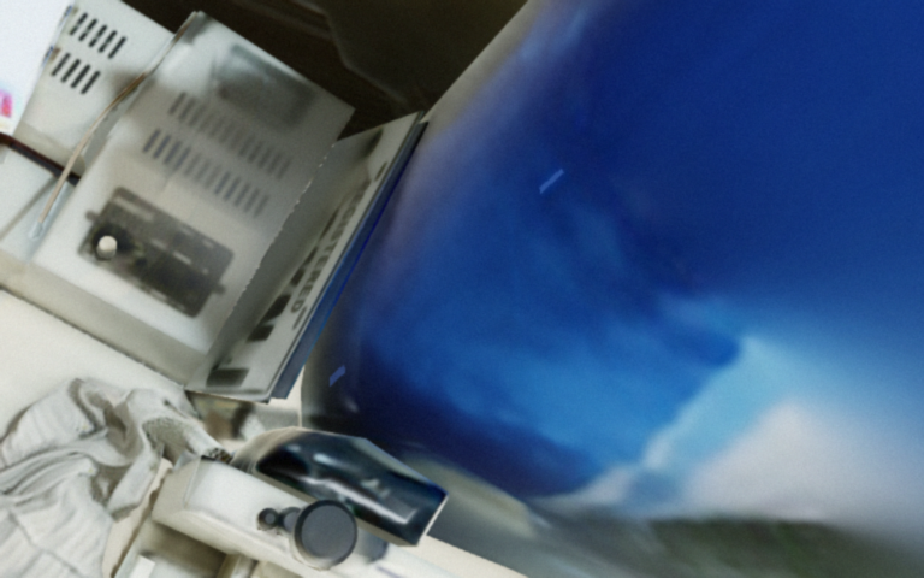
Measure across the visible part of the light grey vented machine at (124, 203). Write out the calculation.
Physical size ~ 22.1 cm
Edge pixels: (57, 315), (230, 30)
Size in pixels = sqrt((230 - 57)**2 + (315 - 30)**2) = 333 px
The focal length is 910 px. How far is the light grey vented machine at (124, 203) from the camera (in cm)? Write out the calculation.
Distance = focal length * physical size / size in pixels = 910 * 22.1 / 333 = 60.4 cm
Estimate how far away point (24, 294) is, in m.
0.61
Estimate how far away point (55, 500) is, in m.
0.56
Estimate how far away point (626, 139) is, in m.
0.39
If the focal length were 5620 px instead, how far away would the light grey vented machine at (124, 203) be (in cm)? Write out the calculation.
Distance = focal length * physical size / size in pixels = 5620 * 22.1 / 333 = 373.0 cm
